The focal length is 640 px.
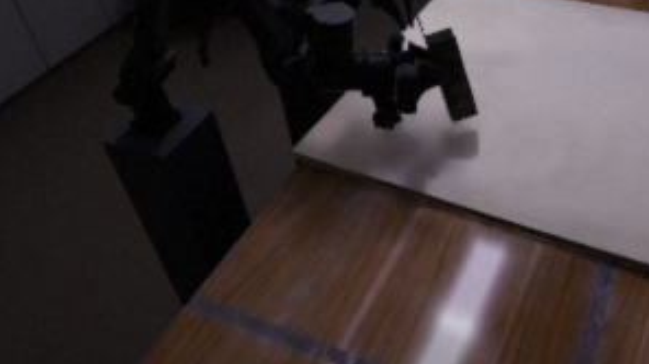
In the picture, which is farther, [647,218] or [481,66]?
[481,66]

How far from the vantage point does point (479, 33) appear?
1192 millimetres

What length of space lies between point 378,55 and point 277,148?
1.538 meters

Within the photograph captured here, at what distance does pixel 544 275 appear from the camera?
2.624 feet

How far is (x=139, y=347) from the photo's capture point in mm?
1892

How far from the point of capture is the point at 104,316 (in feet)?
6.534

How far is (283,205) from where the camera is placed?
96.5cm

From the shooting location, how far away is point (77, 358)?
1901mm

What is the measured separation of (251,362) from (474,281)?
0.953 feet

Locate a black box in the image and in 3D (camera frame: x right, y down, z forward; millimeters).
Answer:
(439,40), at (174, -213, 933)

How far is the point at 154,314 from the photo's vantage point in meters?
1.966

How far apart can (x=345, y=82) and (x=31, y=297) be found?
157.8 centimetres

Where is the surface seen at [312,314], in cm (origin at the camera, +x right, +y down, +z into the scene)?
(-1.2, 16.3, 81.8)

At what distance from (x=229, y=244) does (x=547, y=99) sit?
688mm

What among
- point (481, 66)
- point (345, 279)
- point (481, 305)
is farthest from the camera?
point (481, 66)

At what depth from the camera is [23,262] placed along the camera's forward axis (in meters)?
2.210

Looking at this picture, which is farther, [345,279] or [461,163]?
[461,163]

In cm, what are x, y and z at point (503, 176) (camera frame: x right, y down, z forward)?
(26.3, -0.9, 91.6)
